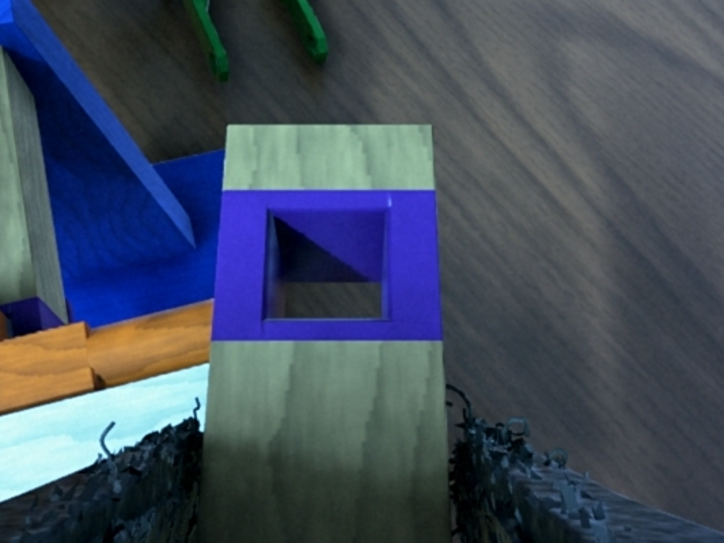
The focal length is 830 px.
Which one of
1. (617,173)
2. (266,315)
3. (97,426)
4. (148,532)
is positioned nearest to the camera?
(148,532)

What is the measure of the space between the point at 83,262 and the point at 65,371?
0.158 metres

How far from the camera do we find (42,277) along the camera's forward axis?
0.538 feet

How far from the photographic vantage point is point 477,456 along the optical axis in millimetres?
82

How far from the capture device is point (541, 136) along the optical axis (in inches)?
13.08

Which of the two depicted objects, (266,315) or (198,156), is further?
(198,156)

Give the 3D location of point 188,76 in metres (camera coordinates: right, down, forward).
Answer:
(-0.071, -0.079, 0.338)

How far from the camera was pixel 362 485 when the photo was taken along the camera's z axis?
0.080 m

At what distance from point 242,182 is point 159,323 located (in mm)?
50

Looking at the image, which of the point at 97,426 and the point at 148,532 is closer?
the point at 148,532

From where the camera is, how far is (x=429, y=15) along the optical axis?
35.3 cm

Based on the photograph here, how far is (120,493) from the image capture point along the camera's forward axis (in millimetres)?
62

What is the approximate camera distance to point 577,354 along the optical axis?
0.299 metres

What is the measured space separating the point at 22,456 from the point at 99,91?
237mm

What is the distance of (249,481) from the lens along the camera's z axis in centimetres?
8.0

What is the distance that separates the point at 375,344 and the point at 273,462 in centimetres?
1.6

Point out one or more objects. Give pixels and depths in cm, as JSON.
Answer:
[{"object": "bar", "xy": [300, 436], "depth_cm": 8.2}, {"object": "green two-armed bracket", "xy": [216, 60], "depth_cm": 31.6}]

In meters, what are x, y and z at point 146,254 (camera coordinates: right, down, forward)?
(-0.075, -0.006, 0.289)
